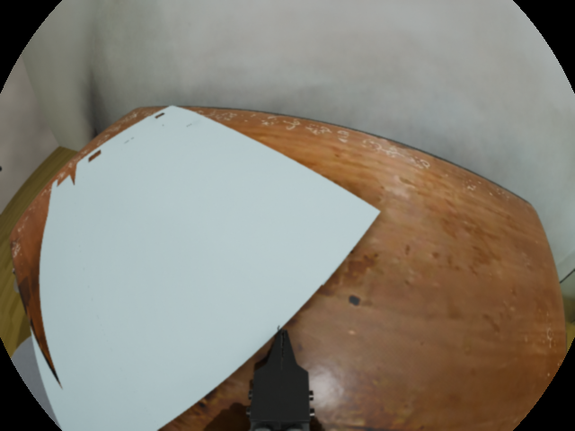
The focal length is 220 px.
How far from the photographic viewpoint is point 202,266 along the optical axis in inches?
5.41

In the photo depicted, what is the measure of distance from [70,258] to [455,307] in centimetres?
34.8

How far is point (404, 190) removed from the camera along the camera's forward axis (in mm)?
197

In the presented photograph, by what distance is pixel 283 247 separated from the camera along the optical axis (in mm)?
148

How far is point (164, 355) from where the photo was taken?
0.098 metres

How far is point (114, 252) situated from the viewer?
140 mm

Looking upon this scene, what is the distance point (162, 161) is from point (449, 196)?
332 millimetres

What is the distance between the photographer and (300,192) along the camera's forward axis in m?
0.182

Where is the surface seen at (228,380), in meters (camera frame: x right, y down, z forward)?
(-0.035, 0.098, 0.098)

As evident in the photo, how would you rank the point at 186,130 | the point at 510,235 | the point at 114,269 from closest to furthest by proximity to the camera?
1. the point at 114,269
2. the point at 510,235
3. the point at 186,130

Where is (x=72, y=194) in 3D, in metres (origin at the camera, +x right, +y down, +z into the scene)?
(-0.300, -0.029, 0.191)

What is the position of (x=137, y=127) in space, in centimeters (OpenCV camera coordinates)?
(-27.2, -16.1, 30.2)

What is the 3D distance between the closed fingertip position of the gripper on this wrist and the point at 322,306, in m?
0.029

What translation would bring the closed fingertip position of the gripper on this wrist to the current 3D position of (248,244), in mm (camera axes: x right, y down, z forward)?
(-24, -48, 30)

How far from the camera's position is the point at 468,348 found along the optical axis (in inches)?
3.81

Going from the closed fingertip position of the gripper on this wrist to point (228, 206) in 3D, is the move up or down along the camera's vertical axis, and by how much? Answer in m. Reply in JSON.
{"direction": "up", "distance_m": 0.076}

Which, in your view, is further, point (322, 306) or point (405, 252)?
point (405, 252)

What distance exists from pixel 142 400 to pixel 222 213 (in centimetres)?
15.3

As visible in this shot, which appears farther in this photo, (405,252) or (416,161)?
(416,161)

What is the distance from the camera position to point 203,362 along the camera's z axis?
0.098 m

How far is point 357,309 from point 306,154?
0.546 feet

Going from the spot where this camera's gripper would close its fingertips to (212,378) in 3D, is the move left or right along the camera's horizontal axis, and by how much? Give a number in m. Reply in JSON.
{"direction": "left", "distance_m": 0.039}

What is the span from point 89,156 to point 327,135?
1.329 ft

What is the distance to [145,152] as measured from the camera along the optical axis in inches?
9.17

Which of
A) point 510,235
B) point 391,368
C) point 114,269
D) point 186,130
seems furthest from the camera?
point 186,130

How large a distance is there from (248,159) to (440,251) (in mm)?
203
